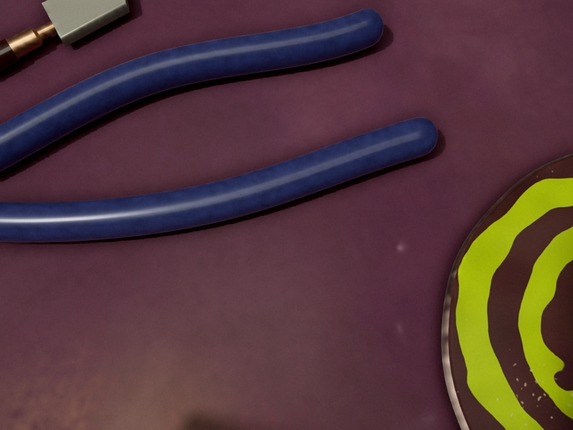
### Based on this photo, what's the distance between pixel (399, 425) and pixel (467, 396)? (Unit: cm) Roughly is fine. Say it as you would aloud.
two centimetres

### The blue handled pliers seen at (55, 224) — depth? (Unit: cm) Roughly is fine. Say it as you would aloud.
seventeen centimetres

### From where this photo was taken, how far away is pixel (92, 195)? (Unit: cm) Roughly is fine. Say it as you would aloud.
eighteen centimetres

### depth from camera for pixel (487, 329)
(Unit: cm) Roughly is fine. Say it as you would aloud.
sixteen centimetres

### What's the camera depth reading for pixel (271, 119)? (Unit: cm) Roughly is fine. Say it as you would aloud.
nineteen centimetres

